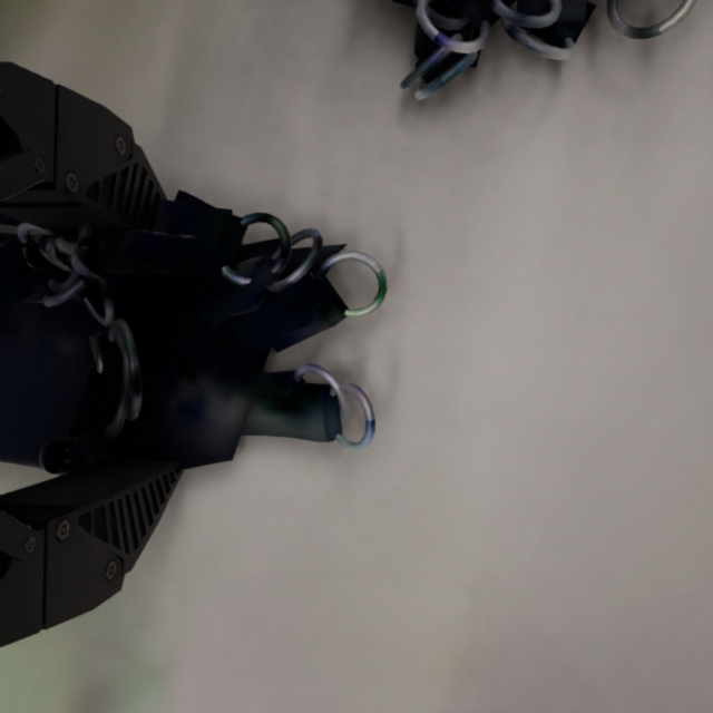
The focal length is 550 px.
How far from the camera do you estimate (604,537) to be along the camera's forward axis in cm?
16.3

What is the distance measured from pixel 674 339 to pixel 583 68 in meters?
0.09

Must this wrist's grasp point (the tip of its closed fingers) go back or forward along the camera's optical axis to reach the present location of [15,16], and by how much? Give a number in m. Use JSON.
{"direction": "forward", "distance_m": 0.024}

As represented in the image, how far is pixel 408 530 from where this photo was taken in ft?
0.59

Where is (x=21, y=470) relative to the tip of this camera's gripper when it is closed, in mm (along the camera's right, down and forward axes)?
(-63, 46, 19)

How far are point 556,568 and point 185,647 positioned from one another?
0.444ft

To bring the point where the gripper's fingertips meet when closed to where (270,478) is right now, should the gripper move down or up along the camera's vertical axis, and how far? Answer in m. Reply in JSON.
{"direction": "down", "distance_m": 0.042}

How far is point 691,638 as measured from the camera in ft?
0.51

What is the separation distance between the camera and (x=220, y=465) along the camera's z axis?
199 millimetres

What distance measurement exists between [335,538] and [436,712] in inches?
2.46

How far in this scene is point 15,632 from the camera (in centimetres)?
11.2

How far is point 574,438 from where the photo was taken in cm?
16.6

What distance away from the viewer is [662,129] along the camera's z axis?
0.528 ft

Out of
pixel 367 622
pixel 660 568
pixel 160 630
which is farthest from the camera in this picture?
pixel 160 630

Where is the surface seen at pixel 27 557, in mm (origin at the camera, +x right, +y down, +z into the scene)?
(-68, 42, 114)

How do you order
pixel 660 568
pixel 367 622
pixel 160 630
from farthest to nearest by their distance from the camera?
pixel 160 630 > pixel 367 622 > pixel 660 568

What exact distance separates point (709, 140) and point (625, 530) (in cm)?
11.5

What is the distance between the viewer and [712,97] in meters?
0.16

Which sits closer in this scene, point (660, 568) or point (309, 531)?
point (660, 568)

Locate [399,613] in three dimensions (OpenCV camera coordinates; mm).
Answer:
(14, 84, 180)

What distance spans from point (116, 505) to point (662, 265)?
0.17 m

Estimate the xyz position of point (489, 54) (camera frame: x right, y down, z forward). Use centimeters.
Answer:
(4.2, -9.7, 17.5)

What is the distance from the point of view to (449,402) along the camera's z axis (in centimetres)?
17.7

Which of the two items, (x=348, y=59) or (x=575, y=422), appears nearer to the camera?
(x=575, y=422)

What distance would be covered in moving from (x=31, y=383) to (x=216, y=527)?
0.09 meters

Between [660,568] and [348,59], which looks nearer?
[660,568]

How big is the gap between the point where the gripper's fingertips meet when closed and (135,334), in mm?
22
